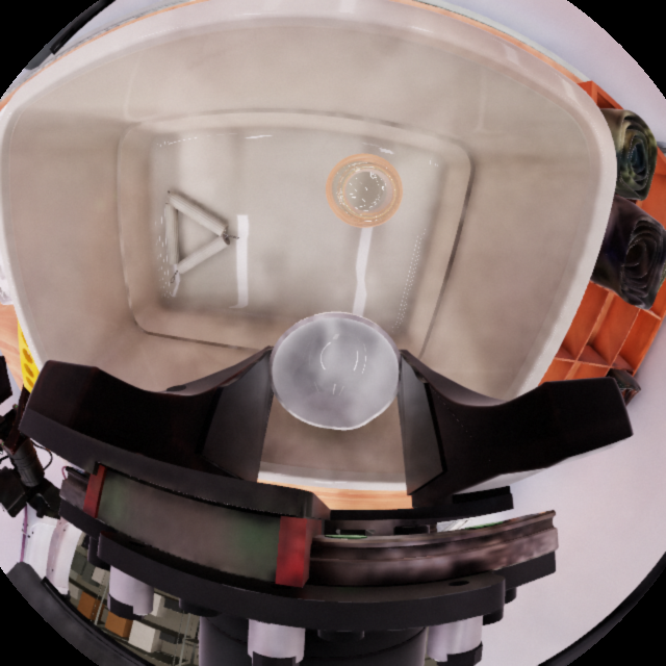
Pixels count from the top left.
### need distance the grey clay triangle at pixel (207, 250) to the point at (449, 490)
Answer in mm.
I get 227 mm.

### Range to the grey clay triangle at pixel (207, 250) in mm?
Around 208 mm.

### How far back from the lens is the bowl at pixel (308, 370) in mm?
Roughly 153 mm.

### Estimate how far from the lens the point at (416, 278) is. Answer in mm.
Its depth is about 226 mm.

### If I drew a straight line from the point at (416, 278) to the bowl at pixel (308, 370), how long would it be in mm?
Close to 130 mm.

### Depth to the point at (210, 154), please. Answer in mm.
177 mm or so.

